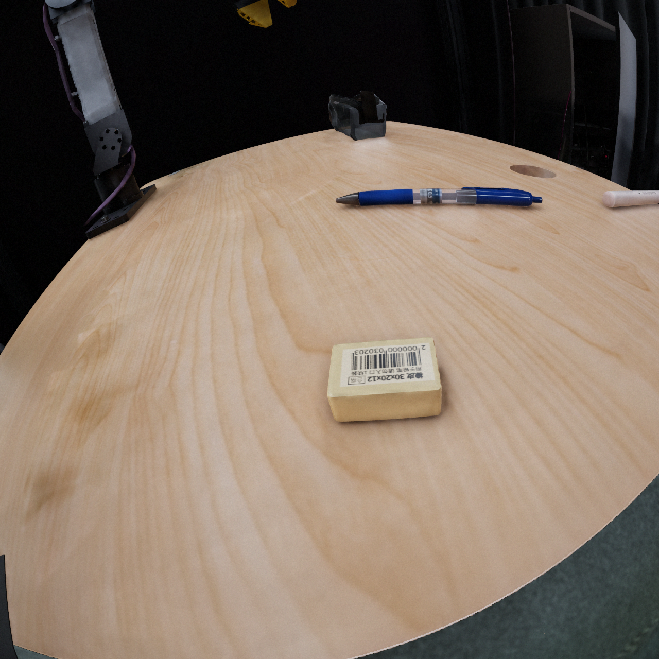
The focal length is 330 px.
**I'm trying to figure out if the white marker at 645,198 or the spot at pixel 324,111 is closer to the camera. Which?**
white marker at 645,198

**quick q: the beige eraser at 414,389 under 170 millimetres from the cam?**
Yes.

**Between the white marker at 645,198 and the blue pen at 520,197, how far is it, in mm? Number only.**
152

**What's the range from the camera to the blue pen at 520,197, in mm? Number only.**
188

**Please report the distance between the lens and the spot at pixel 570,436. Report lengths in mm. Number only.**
75

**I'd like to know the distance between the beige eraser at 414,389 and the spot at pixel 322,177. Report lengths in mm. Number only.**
285

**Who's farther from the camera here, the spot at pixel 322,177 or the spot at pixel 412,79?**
spot at pixel 412,79

